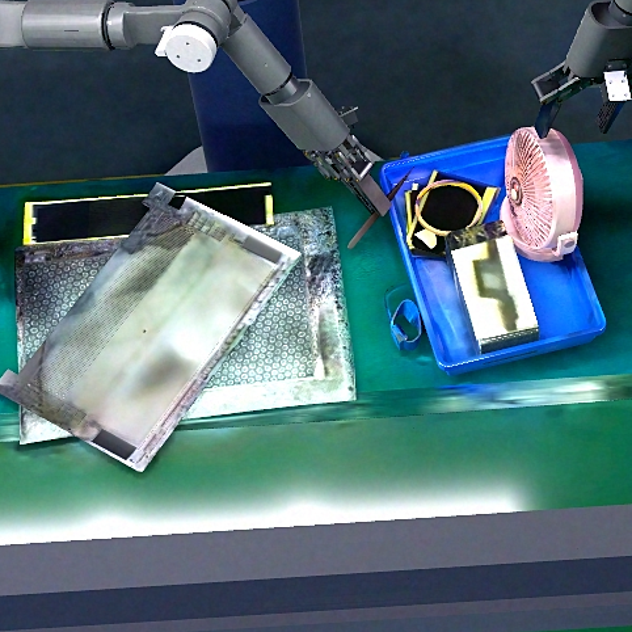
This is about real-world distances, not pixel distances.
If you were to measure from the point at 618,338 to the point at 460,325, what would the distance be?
0.634ft

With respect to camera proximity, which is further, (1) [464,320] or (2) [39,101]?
(2) [39,101]

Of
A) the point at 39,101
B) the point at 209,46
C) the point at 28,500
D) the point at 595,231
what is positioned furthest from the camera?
the point at 39,101

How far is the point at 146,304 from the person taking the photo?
230.7 cm

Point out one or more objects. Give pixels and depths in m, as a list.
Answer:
- whitish rectangular panel (158, 276): 2.328 m
- flat black rectangular sheet (127, 207): 2.391 m
- rectangular box (489, 265): 2.227 m
- silvery dotted sheet (298, 323): 2.283 m
- pink desk fan (551, 219): 2.192 m

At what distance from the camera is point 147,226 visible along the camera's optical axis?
236.9 cm

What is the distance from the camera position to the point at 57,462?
2206 millimetres

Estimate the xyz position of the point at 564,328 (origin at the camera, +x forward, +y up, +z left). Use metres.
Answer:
(2.237, -0.015, -0.304)

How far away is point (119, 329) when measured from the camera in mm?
2290

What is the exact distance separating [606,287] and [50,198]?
0.734m

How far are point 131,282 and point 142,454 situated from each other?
24.7cm

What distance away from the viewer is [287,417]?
2216mm

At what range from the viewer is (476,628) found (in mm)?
1032

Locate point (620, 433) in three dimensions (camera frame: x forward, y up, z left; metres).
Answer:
(2.176, -0.140, -0.362)

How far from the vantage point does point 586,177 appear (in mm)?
2372

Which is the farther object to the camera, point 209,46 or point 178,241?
point 178,241

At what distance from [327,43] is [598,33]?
1.537m

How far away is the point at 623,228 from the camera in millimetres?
2327
